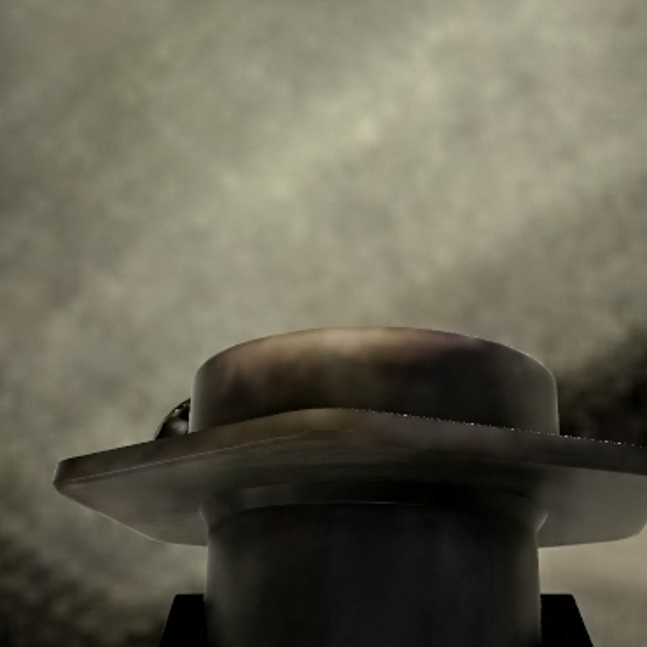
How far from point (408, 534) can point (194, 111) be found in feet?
0.884

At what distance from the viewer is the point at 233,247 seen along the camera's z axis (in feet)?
1.421

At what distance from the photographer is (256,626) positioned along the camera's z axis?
0.153 metres

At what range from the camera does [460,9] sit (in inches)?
14.19

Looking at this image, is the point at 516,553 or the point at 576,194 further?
the point at 576,194

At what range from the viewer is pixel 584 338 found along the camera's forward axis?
1.537 ft

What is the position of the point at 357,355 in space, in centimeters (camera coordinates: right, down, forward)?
(0.5, 0.5, 15.7)

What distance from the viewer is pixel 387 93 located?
0.383 m

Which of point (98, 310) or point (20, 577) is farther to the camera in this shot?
point (20, 577)

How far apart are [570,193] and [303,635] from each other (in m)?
0.303

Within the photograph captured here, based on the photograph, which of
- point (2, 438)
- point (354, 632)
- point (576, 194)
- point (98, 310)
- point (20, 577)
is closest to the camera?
point (354, 632)

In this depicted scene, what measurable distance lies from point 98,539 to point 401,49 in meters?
0.337

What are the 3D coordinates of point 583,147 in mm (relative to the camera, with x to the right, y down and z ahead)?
(104, -70, 399)

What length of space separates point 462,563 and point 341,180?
0.275 metres

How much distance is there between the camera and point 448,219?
42.3 centimetres

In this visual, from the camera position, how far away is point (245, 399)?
162 mm

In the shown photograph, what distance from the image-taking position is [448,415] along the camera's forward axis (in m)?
0.155

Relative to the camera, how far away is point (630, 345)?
471 millimetres

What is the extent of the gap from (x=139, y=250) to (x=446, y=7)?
0.543 ft

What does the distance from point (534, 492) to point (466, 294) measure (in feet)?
0.974

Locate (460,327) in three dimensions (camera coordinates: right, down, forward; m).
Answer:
(0.064, 0.002, 0.465)

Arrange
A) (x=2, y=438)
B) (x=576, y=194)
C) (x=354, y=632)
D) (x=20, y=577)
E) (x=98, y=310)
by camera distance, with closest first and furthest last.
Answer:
(x=354, y=632) < (x=576, y=194) < (x=98, y=310) < (x=2, y=438) < (x=20, y=577)

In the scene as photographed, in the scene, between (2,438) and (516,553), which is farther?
(2,438)
